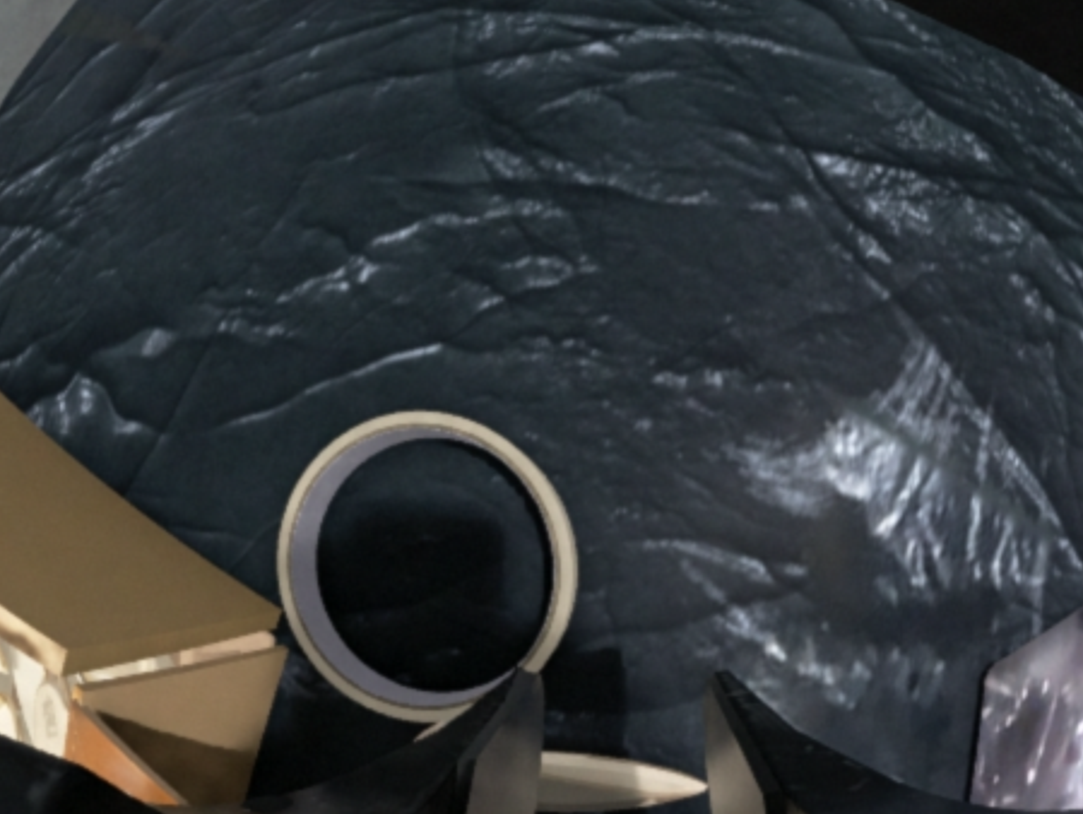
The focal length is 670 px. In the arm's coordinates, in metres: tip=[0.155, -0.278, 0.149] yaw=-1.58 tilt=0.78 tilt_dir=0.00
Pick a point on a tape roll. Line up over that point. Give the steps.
Tape roll: pixel (415, 706)
Where the gripper would land: (623, 619)
Error right in the picture: about -0.060 m
Error up in the picture: about -0.027 m
Picture right, in the arm's axes = (cos(yaw), sin(yaw)) = (cos(-1.58), sin(-1.58)) = (-0.009, -1.000)
Picture up, in the arm's axes = (-sin(yaw), cos(yaw)) = (1.000, -0.009)
Move = error right * picture right + error up * picture up = -0.060 * (-0.009, -1.000) + (-0.027) * (1.000, -0.009) = (-0.026, 0.060) m
New position = tip + move = (0.155, -0.278) + (-0.026, 0.060) = (0.129, -0.218) m
Length of the move = sqrt((-0.026)^2 + 0.060^2) = 0.065 m
Lined up before moving (within 0.02 m)? 0.065 >= 0.02, so no
